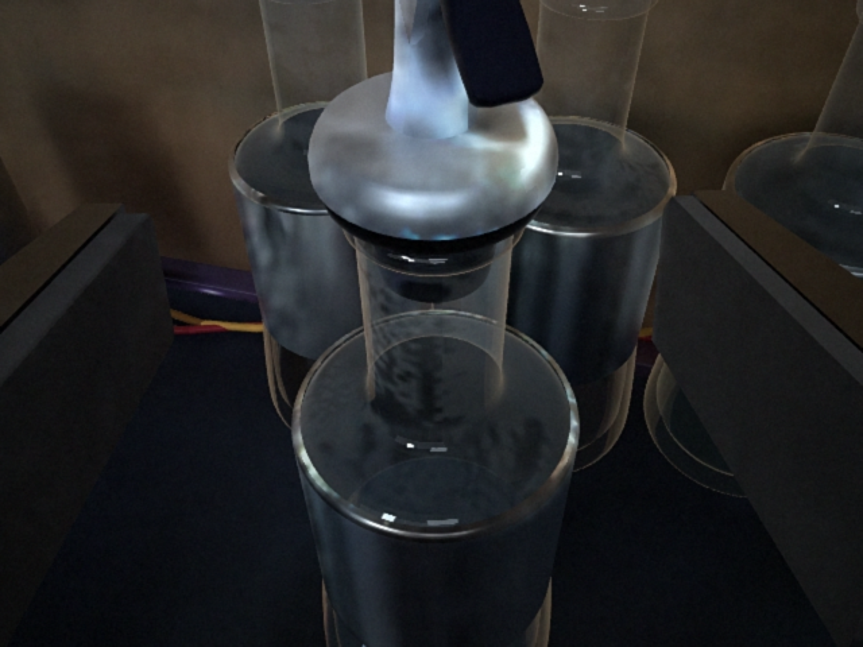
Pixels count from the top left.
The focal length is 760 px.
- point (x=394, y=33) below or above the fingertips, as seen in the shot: above
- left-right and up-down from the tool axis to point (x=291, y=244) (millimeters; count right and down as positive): (-31, +44)
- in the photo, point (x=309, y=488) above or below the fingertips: below
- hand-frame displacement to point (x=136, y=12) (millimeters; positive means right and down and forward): (-90, -6, +206)
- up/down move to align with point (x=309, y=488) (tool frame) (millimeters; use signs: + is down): +61
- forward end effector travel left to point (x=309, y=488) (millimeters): 39
